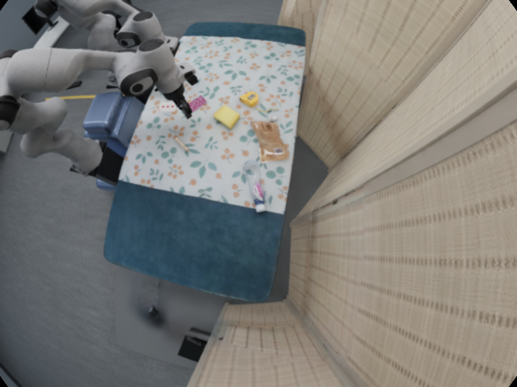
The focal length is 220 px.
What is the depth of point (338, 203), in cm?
63.6
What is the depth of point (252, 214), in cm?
76.9
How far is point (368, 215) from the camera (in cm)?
45.1
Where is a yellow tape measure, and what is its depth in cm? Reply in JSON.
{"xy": [250, 96], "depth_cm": 84.1}
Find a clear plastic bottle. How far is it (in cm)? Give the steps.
Position in the image: (250, 170)
Edge pixels: (250, 160), (260, 204)
Span in pixels = √((260 - 250)² + (204 - 160)²) = 45 px
Real span ≈ 16.0 cm
Distance = focal length · real span / span in pixels = 220 · 16.0 / 45 = 78.2 cm
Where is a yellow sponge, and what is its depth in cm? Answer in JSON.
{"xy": [225, 117], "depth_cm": 82.5}
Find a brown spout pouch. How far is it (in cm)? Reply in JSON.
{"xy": [262, 129], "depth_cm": 82.6}
